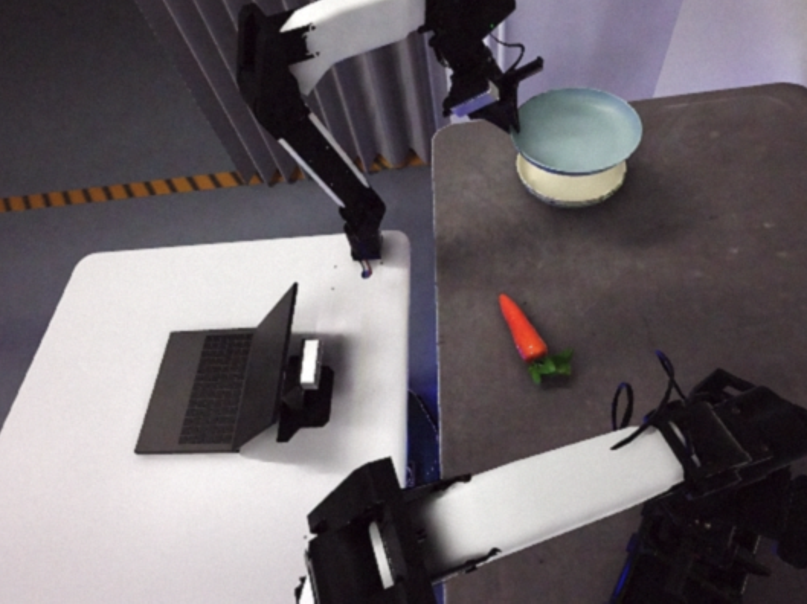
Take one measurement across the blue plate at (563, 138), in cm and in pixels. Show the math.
Actual size ≈ 19.7 cm
Edge pixels: (509, 131), (641, 131)
Apparent size = 641 - 509 = 132 px
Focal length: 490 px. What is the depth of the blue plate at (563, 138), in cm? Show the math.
Depth = focal length * actual size / apparent size = 490 * 19.7 / 132 = 73.1 cm
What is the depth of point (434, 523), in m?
0.292
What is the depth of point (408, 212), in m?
1.973
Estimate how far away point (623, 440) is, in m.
0.322
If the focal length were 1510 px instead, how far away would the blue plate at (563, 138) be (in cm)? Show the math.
Depth = focal length * actual size / apparent size = 1510 * 19.7 / 132 = 225.4 cm
